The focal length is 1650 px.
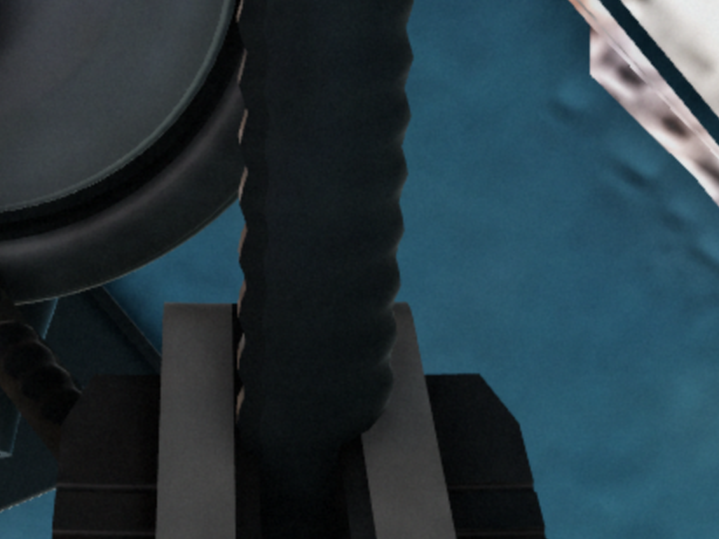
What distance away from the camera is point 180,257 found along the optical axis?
29.0 cm

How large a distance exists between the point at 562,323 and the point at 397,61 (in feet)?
0.702

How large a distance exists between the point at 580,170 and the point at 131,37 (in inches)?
5.42

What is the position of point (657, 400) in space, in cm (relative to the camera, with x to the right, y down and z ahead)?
(5.6, 2.5, 32.5)

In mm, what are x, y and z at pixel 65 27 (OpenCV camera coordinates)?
(-29, -24, 160)

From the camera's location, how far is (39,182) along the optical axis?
170mm

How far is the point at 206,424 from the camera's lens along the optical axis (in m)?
0.111

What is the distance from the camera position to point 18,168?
168 millimetres

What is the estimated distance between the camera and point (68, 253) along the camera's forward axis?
17.4 centimetres

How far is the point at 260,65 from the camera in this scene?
9.6cm

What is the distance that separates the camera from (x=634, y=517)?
347 millimetres

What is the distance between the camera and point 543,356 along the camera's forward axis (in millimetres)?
315

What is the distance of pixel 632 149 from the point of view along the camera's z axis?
0.931ft

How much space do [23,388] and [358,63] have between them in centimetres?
7.2

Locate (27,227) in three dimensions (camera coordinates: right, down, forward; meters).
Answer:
(-0.036, -0.004, 0.175)
